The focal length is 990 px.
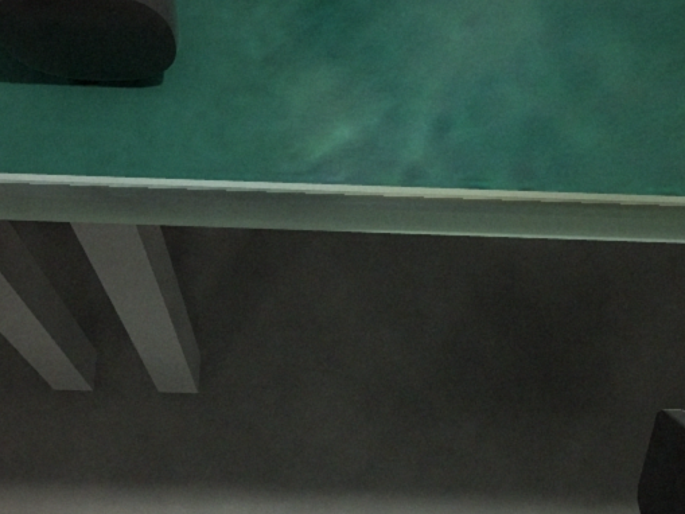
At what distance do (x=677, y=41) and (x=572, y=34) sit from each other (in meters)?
0.031

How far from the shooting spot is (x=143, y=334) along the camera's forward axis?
2.676ft

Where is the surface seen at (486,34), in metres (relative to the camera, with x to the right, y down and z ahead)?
(0.042, -0.065, 0.295)

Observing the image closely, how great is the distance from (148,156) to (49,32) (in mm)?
42

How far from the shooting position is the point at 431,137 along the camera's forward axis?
0.281m

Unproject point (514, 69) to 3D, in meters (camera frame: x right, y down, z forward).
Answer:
(0.050, -0.054, 0.291)

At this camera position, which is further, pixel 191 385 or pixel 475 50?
pixel 191 385

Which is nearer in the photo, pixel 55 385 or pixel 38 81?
pixel 38 81

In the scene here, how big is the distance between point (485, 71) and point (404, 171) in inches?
1.58

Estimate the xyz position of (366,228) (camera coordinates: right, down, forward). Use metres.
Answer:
(0.007, -0.009, 0.296)

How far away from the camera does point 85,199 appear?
281mm

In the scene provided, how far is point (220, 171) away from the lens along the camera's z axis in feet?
0.900

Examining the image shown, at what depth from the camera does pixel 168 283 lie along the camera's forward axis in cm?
76.0

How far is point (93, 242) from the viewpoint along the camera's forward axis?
0.630 metres

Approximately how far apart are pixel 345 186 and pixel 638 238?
0.092m

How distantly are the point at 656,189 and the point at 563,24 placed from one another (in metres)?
0.057

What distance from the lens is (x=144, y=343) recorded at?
0.842m

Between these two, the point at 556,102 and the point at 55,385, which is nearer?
the point at 556,102

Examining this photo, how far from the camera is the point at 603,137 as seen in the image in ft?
0.932

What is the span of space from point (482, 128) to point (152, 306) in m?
0.503

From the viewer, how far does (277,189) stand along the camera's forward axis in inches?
10.77
